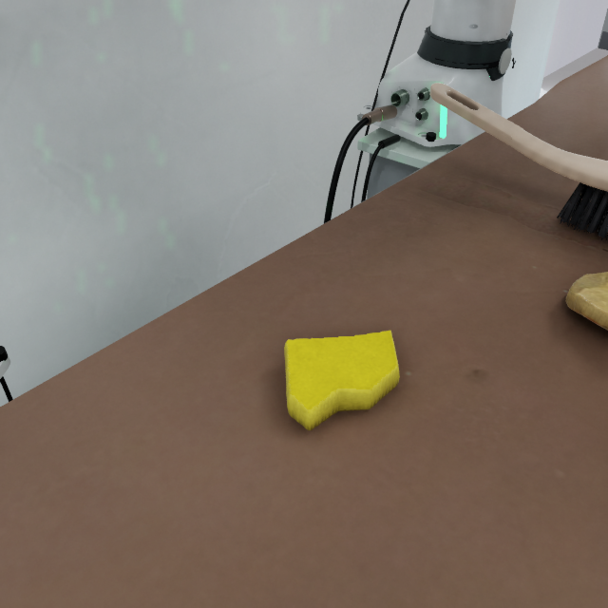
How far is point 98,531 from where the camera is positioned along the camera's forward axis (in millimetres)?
302

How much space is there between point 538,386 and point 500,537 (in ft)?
0.364

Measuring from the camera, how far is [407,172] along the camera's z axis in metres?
0.937

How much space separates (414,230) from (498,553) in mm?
293

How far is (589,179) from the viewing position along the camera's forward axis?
0.481 meters

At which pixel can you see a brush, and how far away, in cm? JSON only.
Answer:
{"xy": [561, 161], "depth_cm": 49.6}

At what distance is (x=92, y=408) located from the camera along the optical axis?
36.7cm

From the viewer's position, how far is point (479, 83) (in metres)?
0.858

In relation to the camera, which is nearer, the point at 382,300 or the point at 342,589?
the point at 342,589

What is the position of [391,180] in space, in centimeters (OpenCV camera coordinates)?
(13.8, -19.5, 96.3)

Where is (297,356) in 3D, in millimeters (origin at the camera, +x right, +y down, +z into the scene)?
(-4, 32, 369)

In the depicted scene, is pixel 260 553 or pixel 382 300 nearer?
pixel 260 553

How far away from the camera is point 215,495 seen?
317 millimetres

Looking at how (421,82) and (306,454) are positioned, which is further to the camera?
(421,82)

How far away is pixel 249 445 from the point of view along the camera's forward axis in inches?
13.47

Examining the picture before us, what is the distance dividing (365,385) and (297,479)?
6.7 centimetres

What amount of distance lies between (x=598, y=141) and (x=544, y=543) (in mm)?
506

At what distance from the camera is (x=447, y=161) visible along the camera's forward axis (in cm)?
62.5
